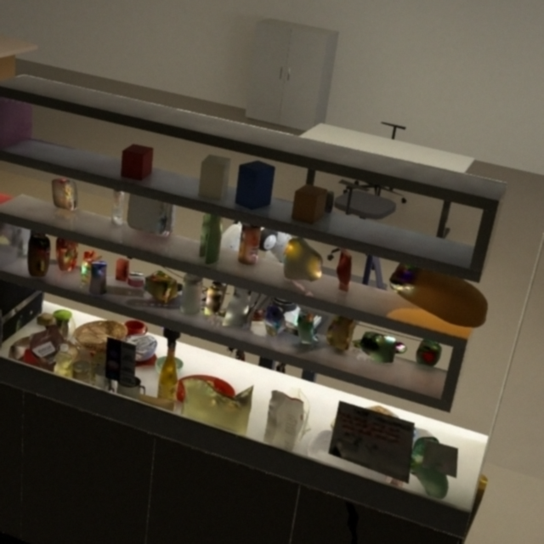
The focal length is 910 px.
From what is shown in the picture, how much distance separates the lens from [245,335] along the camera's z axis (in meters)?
3.265

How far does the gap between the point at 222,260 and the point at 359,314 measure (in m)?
0.553

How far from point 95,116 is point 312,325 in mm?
1041

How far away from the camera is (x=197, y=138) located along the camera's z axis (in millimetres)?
3009

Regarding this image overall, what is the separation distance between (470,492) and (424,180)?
1280 mm

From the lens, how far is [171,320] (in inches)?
129.90

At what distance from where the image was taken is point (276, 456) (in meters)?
3.343

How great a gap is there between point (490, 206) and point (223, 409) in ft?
4.130

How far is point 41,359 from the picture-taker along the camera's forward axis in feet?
12.210

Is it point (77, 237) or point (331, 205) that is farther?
point (77, 237)

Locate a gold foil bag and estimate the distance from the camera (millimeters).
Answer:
(195, 406), 3420 millimeters

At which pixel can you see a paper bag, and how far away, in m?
(286, 431), 3.346 m

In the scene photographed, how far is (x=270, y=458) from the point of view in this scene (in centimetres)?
335.6

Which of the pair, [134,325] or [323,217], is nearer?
[323,217]

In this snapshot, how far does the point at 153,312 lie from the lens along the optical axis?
3.337 meters

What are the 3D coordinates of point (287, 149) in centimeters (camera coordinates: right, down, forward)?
(5.1, -39.8, 294.5)

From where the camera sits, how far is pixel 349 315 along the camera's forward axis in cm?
303.7

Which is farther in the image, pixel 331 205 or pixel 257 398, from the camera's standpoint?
pixel 257 398

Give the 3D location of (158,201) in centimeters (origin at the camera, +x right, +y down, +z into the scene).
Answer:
(-40.5, -25.0, 324.2)
